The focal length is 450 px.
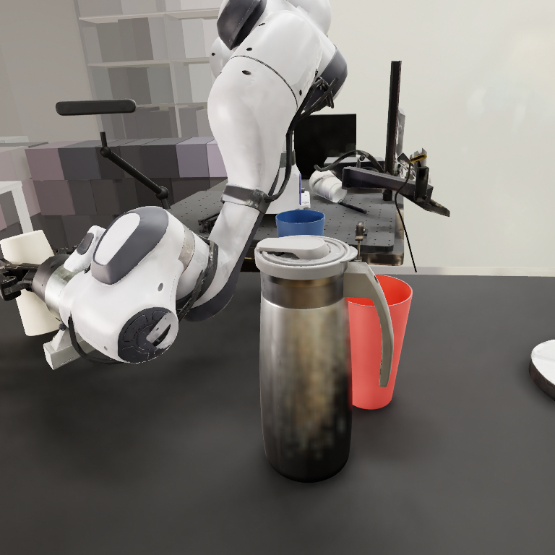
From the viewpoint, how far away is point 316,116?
154.0 cm

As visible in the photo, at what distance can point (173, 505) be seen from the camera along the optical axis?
434mm

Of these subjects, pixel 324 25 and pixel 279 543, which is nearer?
pixel 279 543

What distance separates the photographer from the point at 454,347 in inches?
26.04

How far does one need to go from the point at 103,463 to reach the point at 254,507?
177 millimetres

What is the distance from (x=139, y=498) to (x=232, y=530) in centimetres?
10.2

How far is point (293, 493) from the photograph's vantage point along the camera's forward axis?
44.1 cm

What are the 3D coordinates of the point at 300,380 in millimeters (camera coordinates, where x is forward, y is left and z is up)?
(401, -20, -92)

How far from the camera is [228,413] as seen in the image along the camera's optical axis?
21.68 inches

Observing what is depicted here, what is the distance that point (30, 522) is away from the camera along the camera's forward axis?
0.424 meters

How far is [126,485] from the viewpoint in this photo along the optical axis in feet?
1.501

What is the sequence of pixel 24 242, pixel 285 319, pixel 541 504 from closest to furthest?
1. pixel 285 319
2. pixel 541 504
3. pixel 24 242

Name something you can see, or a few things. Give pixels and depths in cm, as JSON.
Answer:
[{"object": "silver metal jug", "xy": [313, 422], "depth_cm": 41.7}]

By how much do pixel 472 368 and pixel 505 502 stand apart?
0.216m

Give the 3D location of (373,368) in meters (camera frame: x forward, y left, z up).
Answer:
(0.514, -0.110, -0.104)

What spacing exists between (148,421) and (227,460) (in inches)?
4.80

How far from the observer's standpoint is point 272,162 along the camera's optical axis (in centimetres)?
59.6

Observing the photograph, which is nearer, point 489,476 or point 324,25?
point 489,476
